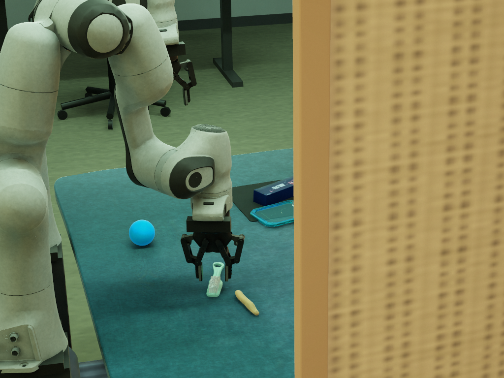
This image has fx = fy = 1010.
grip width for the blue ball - 6 centimetres
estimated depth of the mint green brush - 218 centimetres
